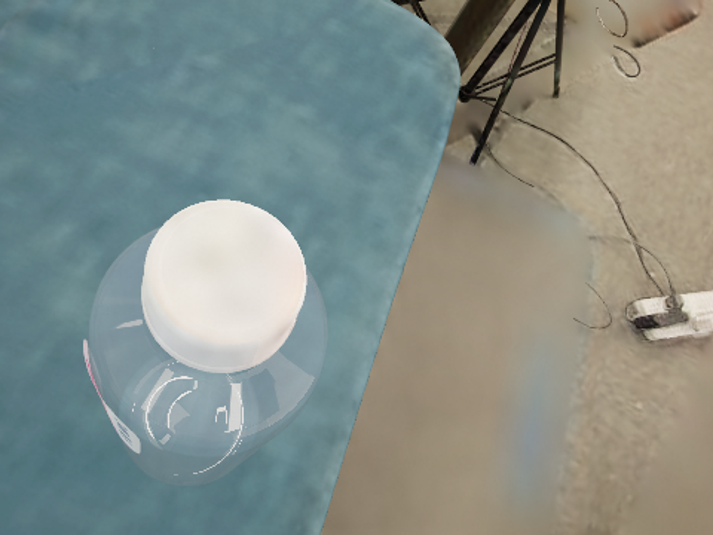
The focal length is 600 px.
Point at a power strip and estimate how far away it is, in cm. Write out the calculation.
Pixel: (646, 323)
Opposite edges: (674, 295), (679, 335)
Span in the image = √((679 − 674)² + (335 − 295)²) = 40 px
Actual span ≈ 8.9 cm
Depth = focal length × actual span / span in the image = 600 × 8.9 / 40 = 133.5 cm
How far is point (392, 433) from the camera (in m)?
1.096
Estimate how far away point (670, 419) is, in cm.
125.6
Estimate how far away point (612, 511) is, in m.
1.146
